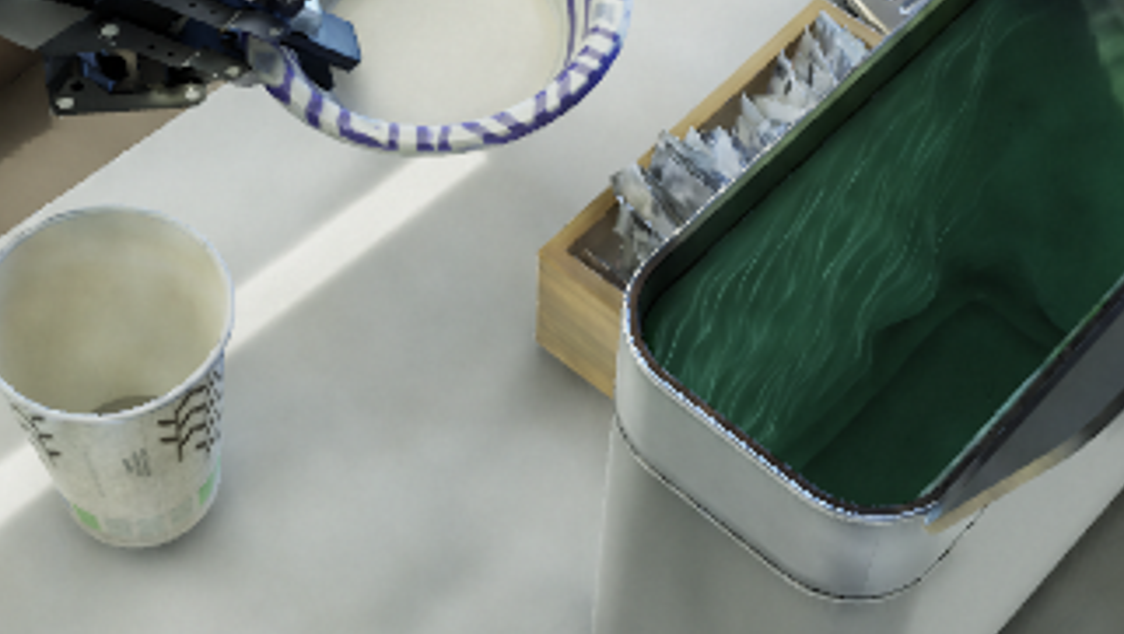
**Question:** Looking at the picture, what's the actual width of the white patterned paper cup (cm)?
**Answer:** 8.4 cm

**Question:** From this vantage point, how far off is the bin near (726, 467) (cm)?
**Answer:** 64.9 cm

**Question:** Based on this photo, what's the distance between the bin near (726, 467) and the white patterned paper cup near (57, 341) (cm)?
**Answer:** 29.8 cm

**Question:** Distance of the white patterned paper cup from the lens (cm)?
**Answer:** 83.1 cm

